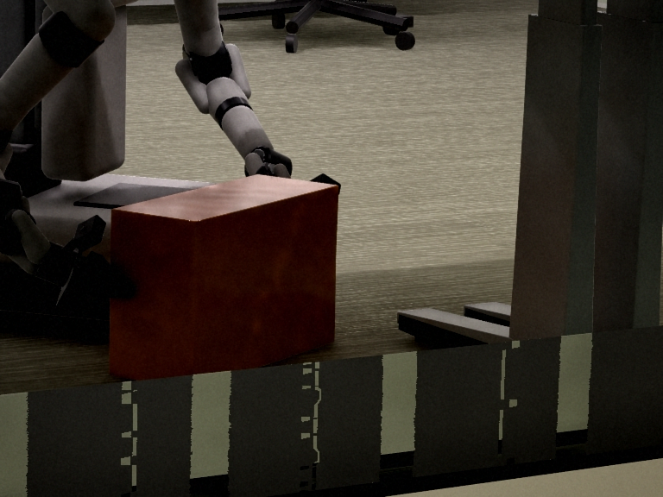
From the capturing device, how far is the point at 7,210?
395.2 cm

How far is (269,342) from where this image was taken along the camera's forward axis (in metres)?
4.123

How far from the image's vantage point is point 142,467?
10.965 feet

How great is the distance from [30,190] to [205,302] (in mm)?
574

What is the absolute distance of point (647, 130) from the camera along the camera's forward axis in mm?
3914

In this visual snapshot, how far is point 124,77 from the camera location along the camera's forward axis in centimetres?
445.0

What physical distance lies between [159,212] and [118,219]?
6.3 cm

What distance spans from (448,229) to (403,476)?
1.743 metres

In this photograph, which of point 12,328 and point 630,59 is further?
point 12,328

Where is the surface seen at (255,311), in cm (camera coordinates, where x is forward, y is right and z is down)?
(407.4, -11.6, 9.5)

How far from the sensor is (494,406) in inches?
141.18

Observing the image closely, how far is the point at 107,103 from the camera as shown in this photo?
438.5cm

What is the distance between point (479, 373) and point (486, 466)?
0.432 feet

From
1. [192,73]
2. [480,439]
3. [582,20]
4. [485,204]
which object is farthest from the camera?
[485,204]

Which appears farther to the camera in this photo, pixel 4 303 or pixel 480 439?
pixel 4 303

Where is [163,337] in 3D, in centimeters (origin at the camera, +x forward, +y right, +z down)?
(396.8, -24.9, 13.2)

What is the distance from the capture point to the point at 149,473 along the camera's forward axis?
3.349 m

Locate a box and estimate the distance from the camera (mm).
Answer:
(195, 307), 3934 mm
